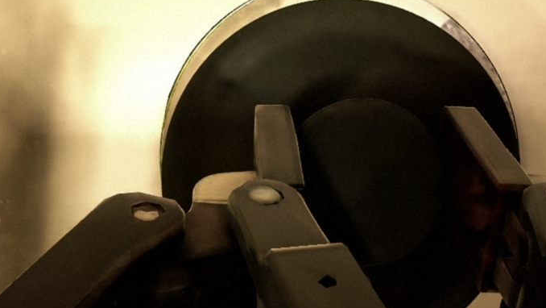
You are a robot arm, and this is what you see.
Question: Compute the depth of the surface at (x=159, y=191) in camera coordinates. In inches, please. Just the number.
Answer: 9.8

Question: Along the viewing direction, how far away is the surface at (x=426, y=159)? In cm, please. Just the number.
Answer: 16.7

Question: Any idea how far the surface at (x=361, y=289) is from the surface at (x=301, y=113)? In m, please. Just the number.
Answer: 0.095

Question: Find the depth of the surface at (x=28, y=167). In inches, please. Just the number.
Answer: 9.6

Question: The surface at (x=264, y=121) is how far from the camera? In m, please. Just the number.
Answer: 0.157

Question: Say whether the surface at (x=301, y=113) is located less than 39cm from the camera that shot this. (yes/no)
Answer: yes

